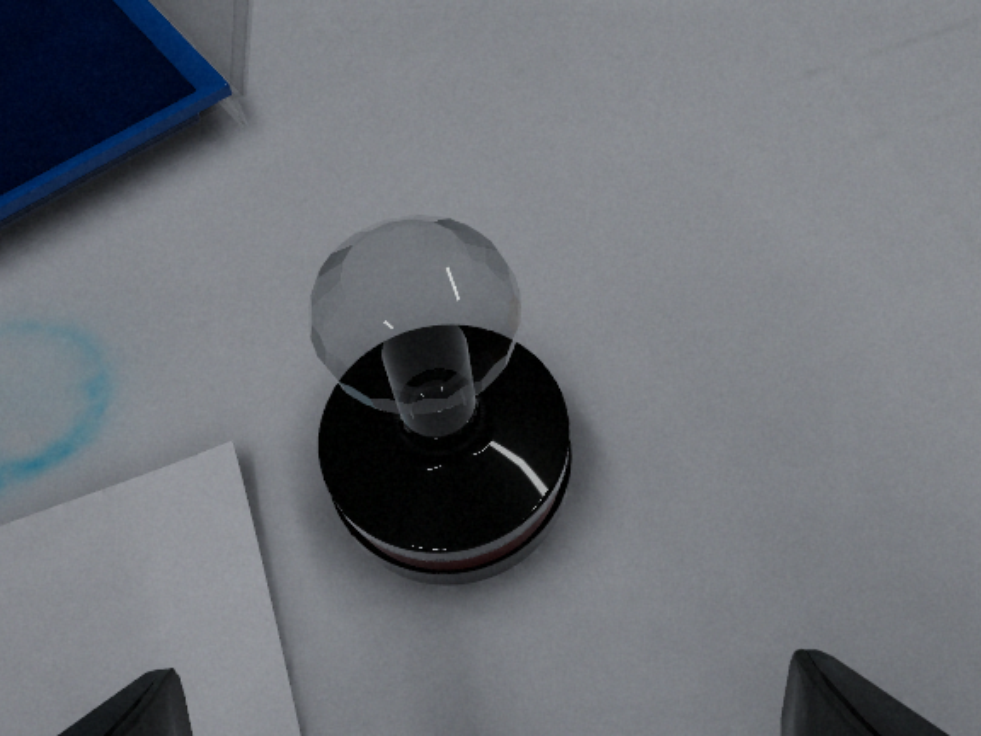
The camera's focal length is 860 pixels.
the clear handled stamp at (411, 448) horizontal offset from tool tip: left 1.3 cm
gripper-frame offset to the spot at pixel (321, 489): left 3.6 cm, down 3.0 cm and forward 9.8 cm
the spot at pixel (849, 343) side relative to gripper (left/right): right
